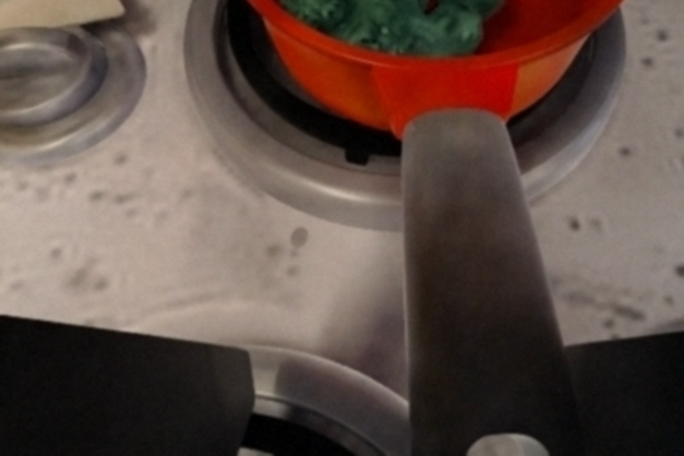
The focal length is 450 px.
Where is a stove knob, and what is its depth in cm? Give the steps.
Position in the image: (53, 92)
Edge pixels: (53, 28), (53, 122)
Apparent size = 122 - 28 = 94 px
Real size: about 2.6 cm
Depth = focal length * real size / apparent size = 450 * 2.6 / 94 = 12.4 cm
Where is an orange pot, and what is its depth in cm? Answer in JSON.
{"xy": [467, 326], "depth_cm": 5.1}
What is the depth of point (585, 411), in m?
0.063
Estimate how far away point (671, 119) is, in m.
0.133
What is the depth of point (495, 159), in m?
0.065
